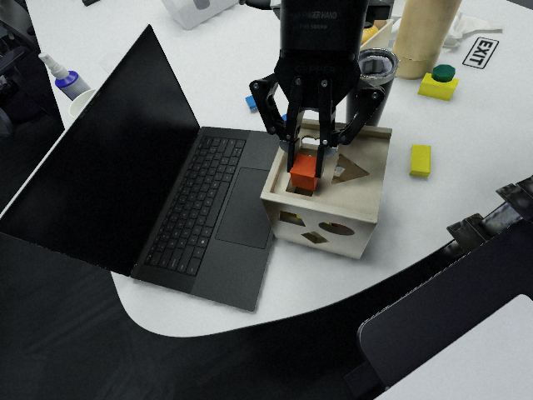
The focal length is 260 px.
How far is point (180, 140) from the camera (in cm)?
52.8
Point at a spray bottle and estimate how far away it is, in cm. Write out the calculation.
Pixel: (72, 91)
Edge pixels: (63, 93), (80, 77)
Span in pixels = sqrt((80 - 63)^2 + (93 - 77)^2) = 23 px
True span: about 5.0 cm
Distance = focal length * true span / span in pixels = 260 * 5.0 / 23 = 56.5 cm
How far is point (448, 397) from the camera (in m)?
0.201
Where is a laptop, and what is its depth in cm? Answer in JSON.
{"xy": [126, 150], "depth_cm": 39.6}
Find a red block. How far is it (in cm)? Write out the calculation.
Pixel: (307, 173)
Edge pixels: (301, 187), (308, 156)
Span in pixels = sqrt((308 - 301)^2 + (187 - 156)^2) = 32 px
True span: about 3.9 cm
Distance = focal length * true span / span in pixels = 260 * 3.9 / 32 = 31.7 cm
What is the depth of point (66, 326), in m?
1.161
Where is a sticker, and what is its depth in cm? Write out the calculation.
Pixel: (488, 46)
Edge pixels: (471, 47), (489, 58)
Span in pixels = sqrt((489 - 471)^2 + (58 - 47)^2) = 21 px
True span: about 4.5 cm
Distance = focal length * true span / span in pixels = 260 * 4.5 / 21 = 55.7 cm
